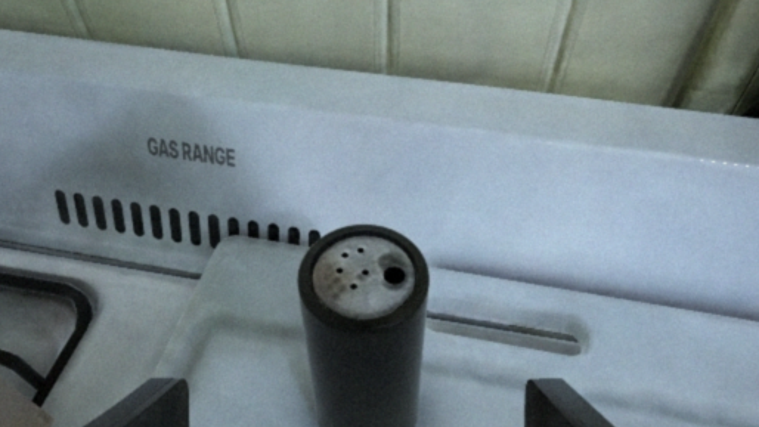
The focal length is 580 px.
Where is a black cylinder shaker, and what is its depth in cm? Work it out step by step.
Location: (380, 395)
Endpoints: (305, 342), (423, 342)
Size in the image = 423 - 305 = 118 px
Real size ~ 3.6 cm
Depth = focal length * real size / size in the image = 580 * 3.6 / 118 = 17.7 cm
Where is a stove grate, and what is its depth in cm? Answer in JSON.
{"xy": [31, 378], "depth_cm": 28.0}
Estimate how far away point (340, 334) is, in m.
0.155
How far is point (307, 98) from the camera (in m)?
0.268
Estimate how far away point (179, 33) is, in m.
0.306
